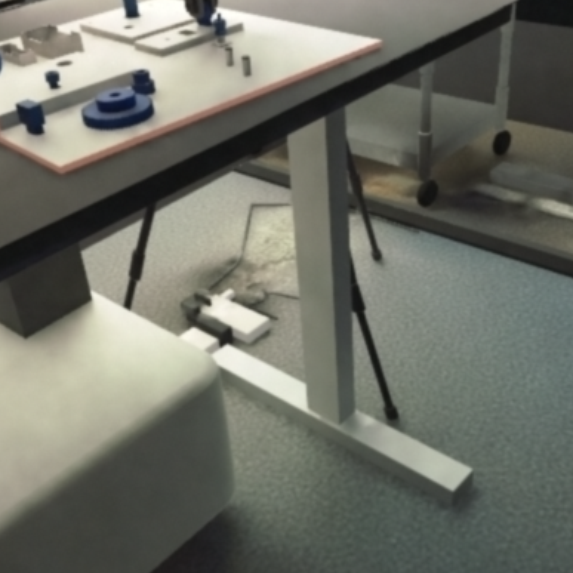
How far back from the lens is the large blue gear at column 125, row 105? Roughly is fine. Tell me briefly.
Somewhere near 68 cm.
How far back from the lens is point column 461, row 187? Roughly is fine. Tell me briefly.
Somewhere near 240 cm.
How far back from the lens is point column 481, row 216? Roughly is fine. Tell me briefly.
Somewhere near 224 cm.
How far back from the lens is point column 507, row 467? Roughly is fine. Tell me briefly.
Somewhere near 146 cm.
How far back from the lens is point column 381, row 262? Roughly is fine. Tell me briefly.
Somewhere near 208 cm.
How far back from the lens is point column 248, row 179? Roughly is fine. Tell me briefly.
Somewhere near 255 cm.
Pick the nearer of point column 290, row 305 and point column 2, row 138. Answer in a sentence.
Point column 2, row 138 is closer to the camera.
